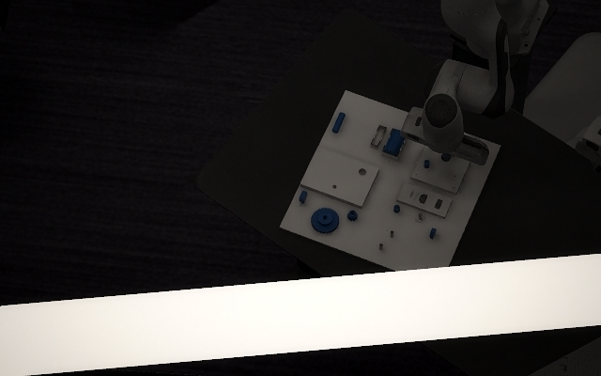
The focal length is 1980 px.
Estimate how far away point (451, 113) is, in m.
4.175
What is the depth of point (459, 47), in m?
4.652
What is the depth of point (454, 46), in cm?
466.2
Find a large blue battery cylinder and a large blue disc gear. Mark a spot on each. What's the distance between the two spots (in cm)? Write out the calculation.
Large blue battery cylinder: at (393, 145), depth ≈ 448.5 cm
Large blue disc gear: at (324, 218), depth ≈ 443.3 cm
Gap in the image plane ≈ 22.8 cm
Depth gap = 448.5 - 443.3 = 5.2 cm
Total distance = √(gap in the image plane² + depth gap²) = √(22.8² + 5.2²) = 23.4 cm
